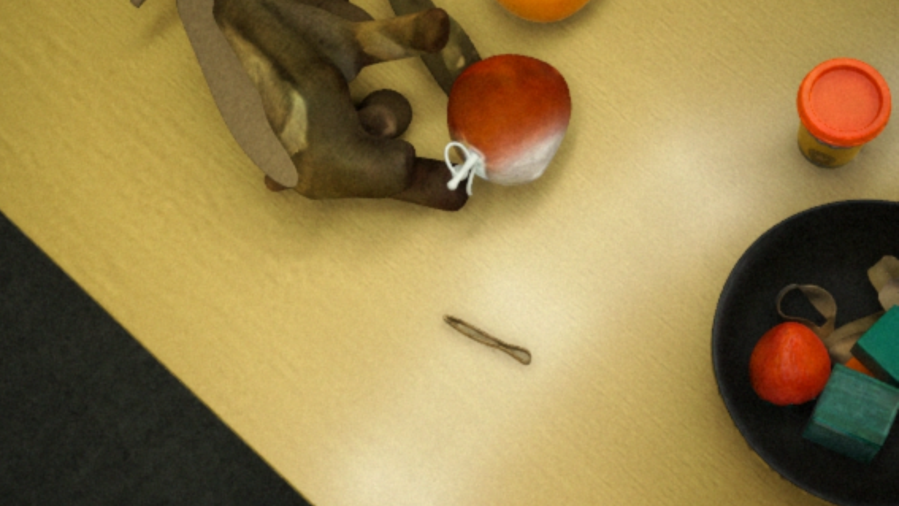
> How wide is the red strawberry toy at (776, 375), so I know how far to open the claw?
4.3cm
